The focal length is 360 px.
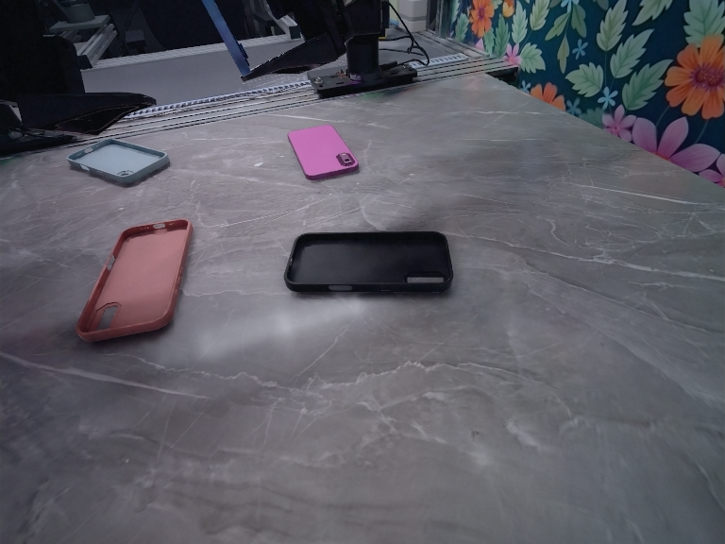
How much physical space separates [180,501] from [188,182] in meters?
0.389

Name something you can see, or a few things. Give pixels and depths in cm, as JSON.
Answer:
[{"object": "black phone case", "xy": [430, 258], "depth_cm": 34.4}, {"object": "pink phone case", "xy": [145, 283], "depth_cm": 34.1}, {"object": "light blue phone case", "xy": [109, 164], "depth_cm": 52.5}]

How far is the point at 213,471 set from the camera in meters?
0.221

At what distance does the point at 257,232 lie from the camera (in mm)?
392

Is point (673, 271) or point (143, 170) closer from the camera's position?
point (673, 271)

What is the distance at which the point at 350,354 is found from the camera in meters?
0.275

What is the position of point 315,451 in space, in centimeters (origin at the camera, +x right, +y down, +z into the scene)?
(-2.9, 11.2, 22.6)

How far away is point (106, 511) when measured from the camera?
8.25 inches

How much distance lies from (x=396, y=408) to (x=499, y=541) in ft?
0.288

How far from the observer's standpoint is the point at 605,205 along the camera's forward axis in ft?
1.281

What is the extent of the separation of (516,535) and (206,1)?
14.38 inches

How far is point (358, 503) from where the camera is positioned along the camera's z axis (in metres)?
0.205

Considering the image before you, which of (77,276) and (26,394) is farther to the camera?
(77,276)

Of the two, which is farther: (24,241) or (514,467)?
(24,241)

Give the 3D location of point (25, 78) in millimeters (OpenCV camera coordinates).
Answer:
(-239, -137, 257)

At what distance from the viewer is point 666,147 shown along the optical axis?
1.707 ft

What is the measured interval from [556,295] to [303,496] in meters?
0.245

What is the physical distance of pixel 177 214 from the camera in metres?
0.427
